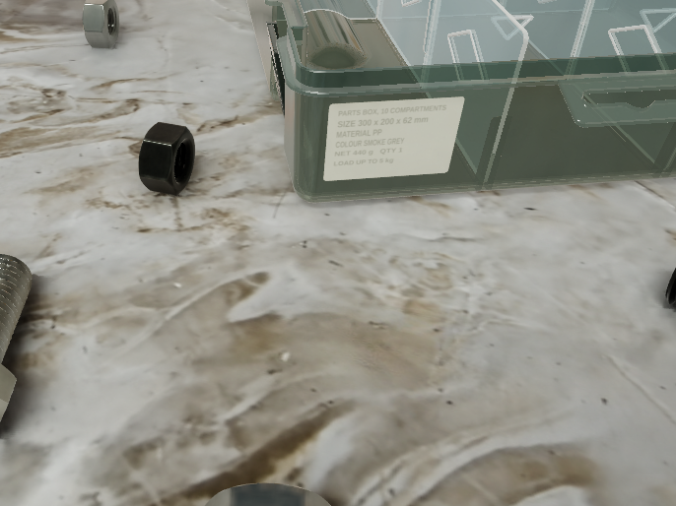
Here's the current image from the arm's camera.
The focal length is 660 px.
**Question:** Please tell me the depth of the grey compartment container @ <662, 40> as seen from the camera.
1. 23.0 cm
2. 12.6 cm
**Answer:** 1

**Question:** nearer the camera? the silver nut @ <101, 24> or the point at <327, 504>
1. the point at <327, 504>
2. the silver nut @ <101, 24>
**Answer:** 1

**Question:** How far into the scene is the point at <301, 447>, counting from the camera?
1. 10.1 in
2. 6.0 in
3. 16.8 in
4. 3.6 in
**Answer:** 2

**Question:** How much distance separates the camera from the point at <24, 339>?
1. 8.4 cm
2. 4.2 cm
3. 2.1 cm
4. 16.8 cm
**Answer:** 4

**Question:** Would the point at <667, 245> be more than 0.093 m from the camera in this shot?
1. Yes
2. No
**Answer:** 1

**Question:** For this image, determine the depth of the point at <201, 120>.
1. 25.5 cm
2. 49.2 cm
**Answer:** 1

